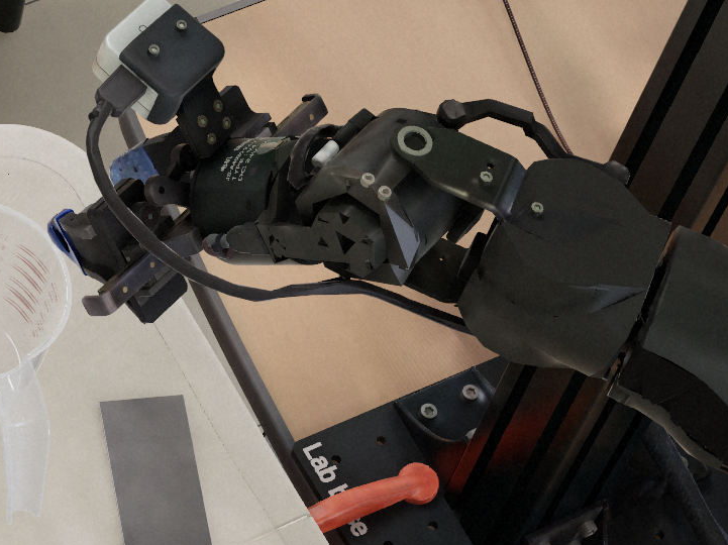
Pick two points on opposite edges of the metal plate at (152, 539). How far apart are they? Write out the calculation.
Real span ≈ 4.4 cm
Opposite edges: (121, 531), (206, 516)
Span in pixels = sqrt((206 - 121)^2 + (531 - 516)^2) = 86 px
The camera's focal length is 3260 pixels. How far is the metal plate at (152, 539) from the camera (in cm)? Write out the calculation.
Depth = focal length * real span / span in pixels = 3260 * 4.4 / 86 = 166.8 cm
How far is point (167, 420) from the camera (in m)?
1.65
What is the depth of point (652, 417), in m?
1.38
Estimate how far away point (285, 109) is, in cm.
200.5
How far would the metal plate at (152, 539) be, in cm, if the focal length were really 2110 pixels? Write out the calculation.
Depth = focal length * real span / span in pixels = 2110 * 4.4 / 86 = 108.0 cm
